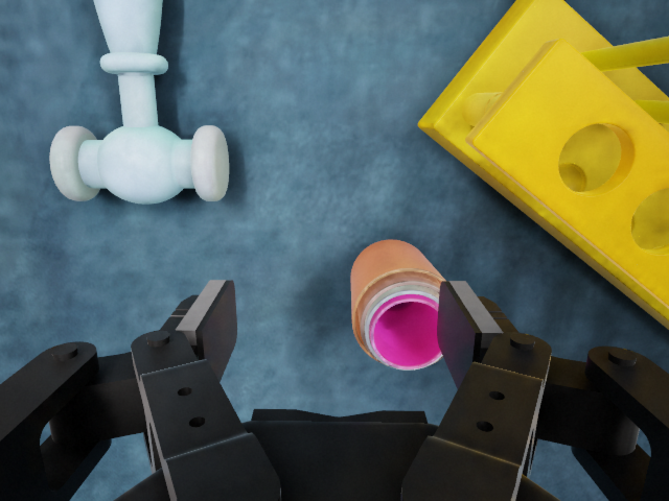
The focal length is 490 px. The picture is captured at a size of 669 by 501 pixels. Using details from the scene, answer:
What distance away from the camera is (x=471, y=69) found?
217 millimetres

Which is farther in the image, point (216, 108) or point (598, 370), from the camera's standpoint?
point (216, 108)

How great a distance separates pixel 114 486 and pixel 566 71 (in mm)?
328

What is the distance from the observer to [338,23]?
21.8cm

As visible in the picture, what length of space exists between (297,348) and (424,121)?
13.7 centimetres

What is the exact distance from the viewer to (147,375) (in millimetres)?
86

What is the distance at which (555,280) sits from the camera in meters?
0.26

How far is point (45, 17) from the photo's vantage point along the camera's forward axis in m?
0.22

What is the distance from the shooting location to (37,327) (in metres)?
0.27

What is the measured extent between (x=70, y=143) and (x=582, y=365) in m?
0.21

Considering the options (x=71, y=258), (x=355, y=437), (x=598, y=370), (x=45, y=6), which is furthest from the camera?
(x=71, y=258)

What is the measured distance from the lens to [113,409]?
0.10 m

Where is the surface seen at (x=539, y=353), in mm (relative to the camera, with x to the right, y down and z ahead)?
(43, 22, 105)

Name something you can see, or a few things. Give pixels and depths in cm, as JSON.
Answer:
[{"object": "white cup", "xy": [413, 290], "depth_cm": 19.3}, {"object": "light blue toy hammer", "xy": [161, 170], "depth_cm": 20.7}, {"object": "yellow test tube rack", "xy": [649, 189], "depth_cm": 15.3}, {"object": "orange cup", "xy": [384, 255], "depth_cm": 22.1}]

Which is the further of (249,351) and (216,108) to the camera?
(249,351)

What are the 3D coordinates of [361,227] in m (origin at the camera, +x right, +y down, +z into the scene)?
(0.013, -0.012, 0.247)

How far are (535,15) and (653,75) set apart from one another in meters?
0.07

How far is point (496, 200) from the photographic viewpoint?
9.58 inches
